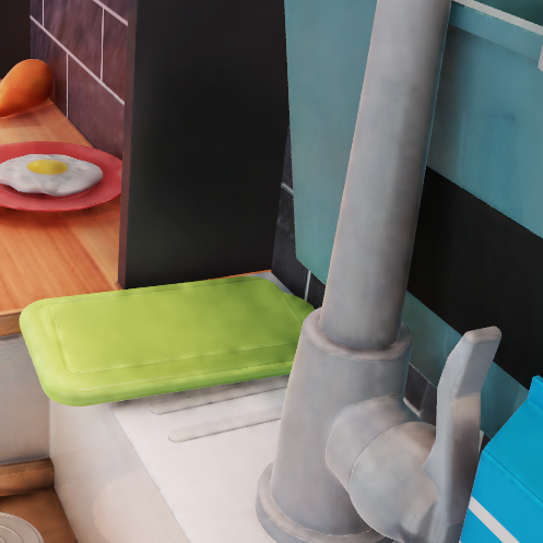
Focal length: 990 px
Operator: What's farther from the viewpoint: the tap lever at (393, 499) or the orange carrot at (31, 93)?
Robot: That would be the orange carrot.
Operator: camera-to-spot at (87, 347) minus camera-to-spot at (343, 155), in inches?
Robot: That's about 2.1 inches.
Operator: What depth does the camera see the green tray at (113, 344) at, in inches?
Robot: Close to 16.0 inches.
